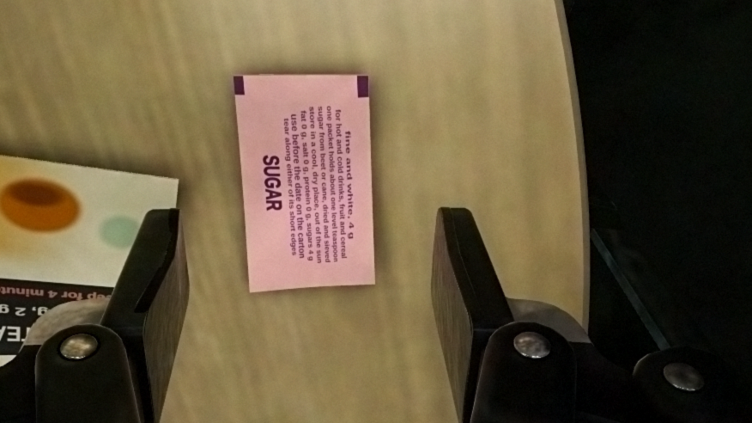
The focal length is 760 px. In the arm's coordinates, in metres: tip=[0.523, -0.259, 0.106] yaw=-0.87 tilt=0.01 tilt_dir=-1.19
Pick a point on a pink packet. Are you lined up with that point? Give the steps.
Pink packet: pixel (306, 163)
Going straight down, the gripper lands at: (307, 148)
Offset right in the picture ≈ 0.000 m
Offset up in the picture ≈ -0.004 m
Picture right, in the arm's axes = (cos(yaw), sin(yaw)) = (cos(-0.87), sin(-0.87)) = (0.645, -0.764)
Picture up, in the arm's axes = (-sin(yaw), cos(yaw)) = (0.764, 0.645)
Move = offset right × picture right + offset up × picture up = 0.000 × (0.645, -0.764) + (-0.004) × (0.764, 0.645) = (-0.003, -0.003) m
Goal = tip + move = (0.523, -0.259) + (-0.003, -0.003) = (0.520, -0.262) m
Length of the move = √((-0.003)² + (-0.003)²) = 0.004 m
Lined up (within 0.02 m)? 0.004 < 0.02, so yes
